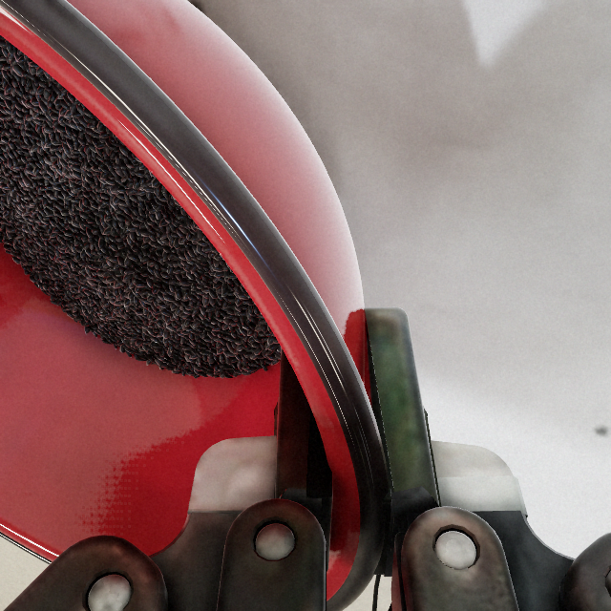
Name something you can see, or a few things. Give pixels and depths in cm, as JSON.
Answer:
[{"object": "black grains", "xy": [79, 226], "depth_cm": 16.2}, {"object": "red bowl", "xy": [265, 154], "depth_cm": 8.9}]

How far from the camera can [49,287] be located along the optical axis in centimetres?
18.4

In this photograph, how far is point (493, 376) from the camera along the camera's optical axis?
16.3 centimetres

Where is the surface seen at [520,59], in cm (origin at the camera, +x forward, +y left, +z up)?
(11.4, -3.5, 4.0)

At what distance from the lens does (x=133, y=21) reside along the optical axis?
8.3 cm

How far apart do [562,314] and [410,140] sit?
4.7 cm

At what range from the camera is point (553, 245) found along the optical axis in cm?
13.3

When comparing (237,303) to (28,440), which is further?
(28,440)

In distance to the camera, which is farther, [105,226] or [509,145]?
[105,226]

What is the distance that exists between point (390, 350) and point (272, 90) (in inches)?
1.69

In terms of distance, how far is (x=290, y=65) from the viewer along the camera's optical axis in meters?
0.134

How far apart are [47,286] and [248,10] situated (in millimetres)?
94

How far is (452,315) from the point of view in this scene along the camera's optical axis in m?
0.156

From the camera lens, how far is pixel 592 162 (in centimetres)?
11.9

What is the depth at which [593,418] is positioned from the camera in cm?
15.7

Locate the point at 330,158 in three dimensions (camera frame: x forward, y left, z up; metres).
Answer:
(0.143, -0.005, 0.030)

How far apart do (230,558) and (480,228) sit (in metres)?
0.084

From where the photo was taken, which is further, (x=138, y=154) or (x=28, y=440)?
(x=28, y=440)
